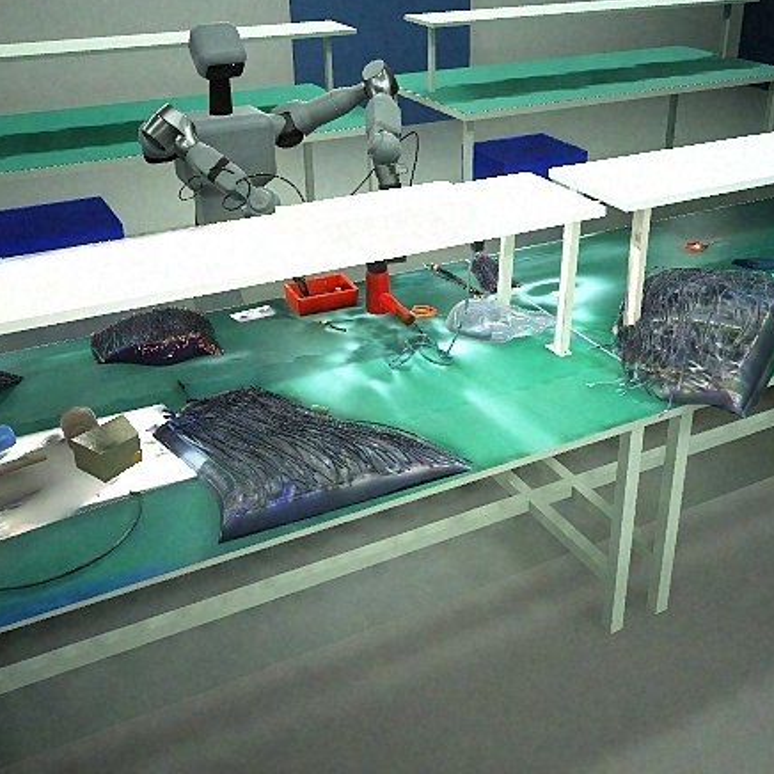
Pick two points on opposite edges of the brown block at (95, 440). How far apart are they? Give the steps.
Actual span ≈ 13.0 cm
Edges: (74, 453), (129, 421)
Span in pixels = √((129 − 74)² + (453 − 421)²) = 64 px
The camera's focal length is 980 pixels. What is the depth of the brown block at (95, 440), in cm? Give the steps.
Depth = focal length × actual span ÷ span in pixels = 980 × 13.0 ÷ 64 = 199.1 cm
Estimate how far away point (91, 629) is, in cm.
269.5
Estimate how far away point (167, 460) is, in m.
2.097
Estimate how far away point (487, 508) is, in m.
2.894
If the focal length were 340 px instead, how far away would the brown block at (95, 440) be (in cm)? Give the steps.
Depth = focal length × actual span ÷ span in pixels = 340 × 13.0 ÷ 64 = 69.1 cm
